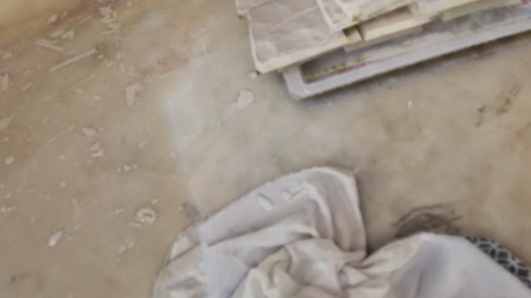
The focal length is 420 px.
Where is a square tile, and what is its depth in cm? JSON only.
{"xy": [285, 34], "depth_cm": 47.7}
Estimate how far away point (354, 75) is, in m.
0.458
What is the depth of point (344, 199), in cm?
37.9
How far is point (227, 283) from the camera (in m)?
0.339
